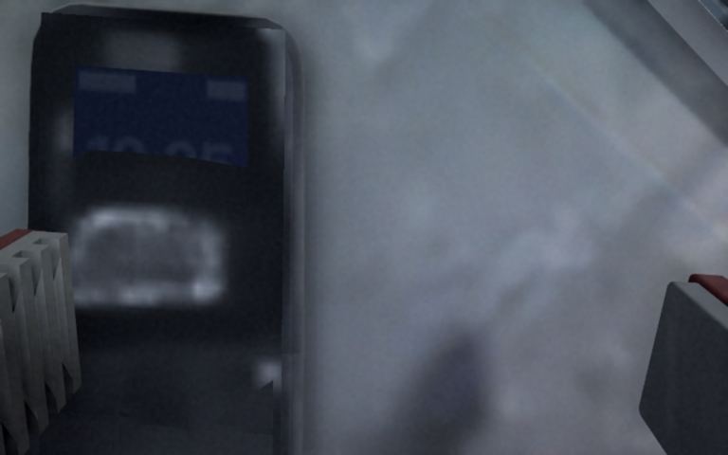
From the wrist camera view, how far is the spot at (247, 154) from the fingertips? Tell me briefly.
Distance from the fingertips to the spot at (247, 154): 4.4 cm.
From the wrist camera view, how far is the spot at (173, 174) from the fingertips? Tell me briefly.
Distance from the fingertips to the spot at (173, 174): 4.9 cm.
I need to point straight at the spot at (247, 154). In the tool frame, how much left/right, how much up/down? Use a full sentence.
Move 2.0 cm to the left and 1.4 cm up.
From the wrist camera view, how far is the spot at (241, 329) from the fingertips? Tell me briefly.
Distance from the fingertips to the spot at (241, 329): 3.7 cm.
